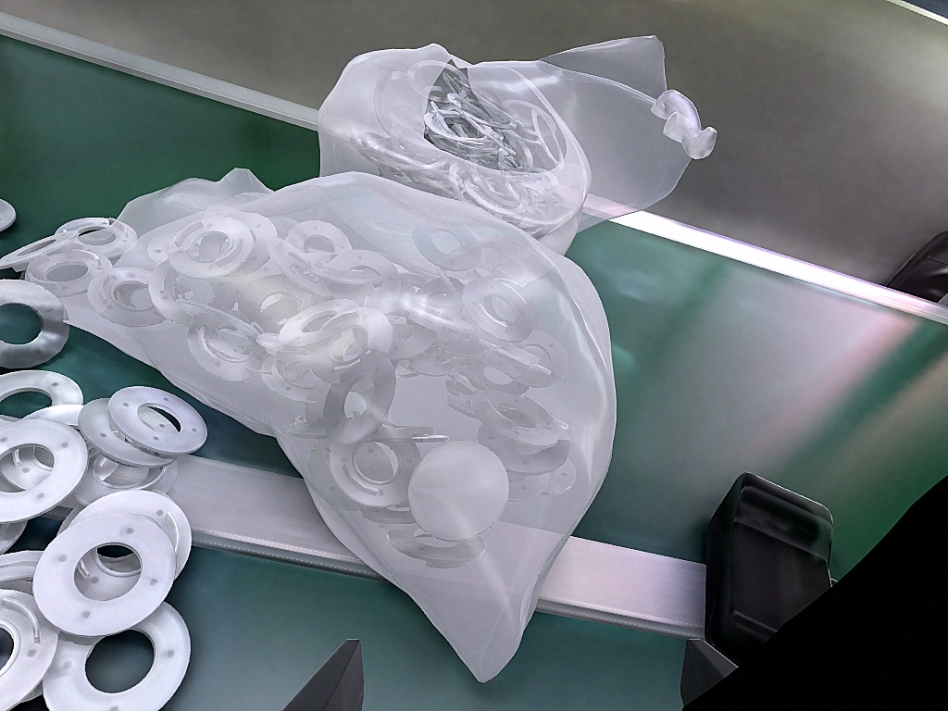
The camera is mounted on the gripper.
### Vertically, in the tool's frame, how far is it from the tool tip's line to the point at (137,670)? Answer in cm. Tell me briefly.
Approximately 8.2 centimetres down.

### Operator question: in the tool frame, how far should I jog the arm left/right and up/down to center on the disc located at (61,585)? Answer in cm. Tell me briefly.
You'd move 15.9 centimetres to the left and 4.5 centimetres down.

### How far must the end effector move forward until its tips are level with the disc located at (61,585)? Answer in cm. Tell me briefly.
Still 7.8 centimetres.

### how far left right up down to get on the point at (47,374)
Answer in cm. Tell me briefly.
Correction is 22.1 centimetres to the left and 0.3 centimetres up.

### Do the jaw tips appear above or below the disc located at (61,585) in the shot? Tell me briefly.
The jaw tips appear below the disc located at (61,585) in the shot.

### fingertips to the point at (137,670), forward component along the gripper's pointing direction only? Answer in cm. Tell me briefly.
7.6 centimetres forward.

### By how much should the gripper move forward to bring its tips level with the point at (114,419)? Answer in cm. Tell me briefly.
14.0 centimetres.

